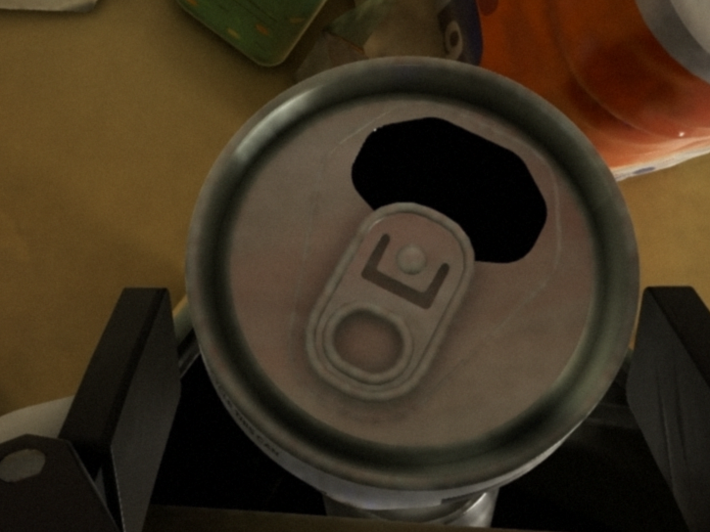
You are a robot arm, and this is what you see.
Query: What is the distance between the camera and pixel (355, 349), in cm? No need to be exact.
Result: Somewhere near 10 centimeters.
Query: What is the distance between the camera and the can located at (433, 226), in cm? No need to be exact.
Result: Somewhere near 10 centimeters.
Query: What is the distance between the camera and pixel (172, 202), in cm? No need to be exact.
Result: Somewhere near 51 centimeters.
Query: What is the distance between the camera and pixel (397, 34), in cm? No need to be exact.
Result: Somewhere near 42 centimeters.
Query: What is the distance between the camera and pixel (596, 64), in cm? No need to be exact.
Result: Somewhere near 32 centimeters.
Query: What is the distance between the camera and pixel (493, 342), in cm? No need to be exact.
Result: Somewhere near 10 centimeters.
